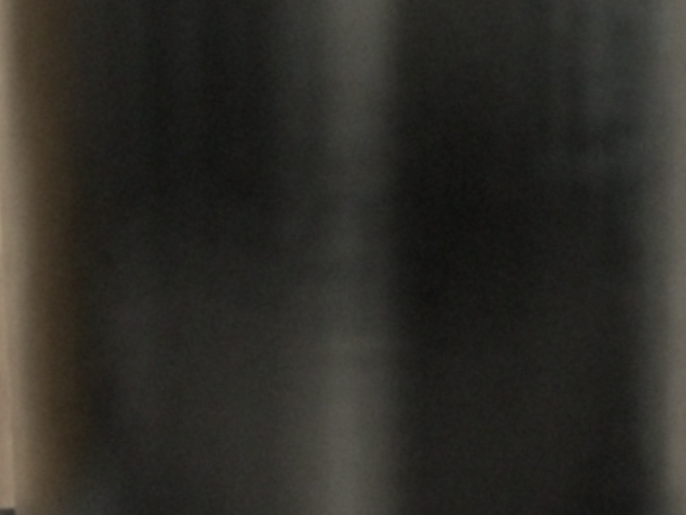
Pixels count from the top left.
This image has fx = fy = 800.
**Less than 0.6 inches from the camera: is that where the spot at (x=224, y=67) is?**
No

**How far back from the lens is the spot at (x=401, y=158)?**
The depth is 3.7 centimeters.

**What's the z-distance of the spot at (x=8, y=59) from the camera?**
Its depth is about 4.5 centimeters.

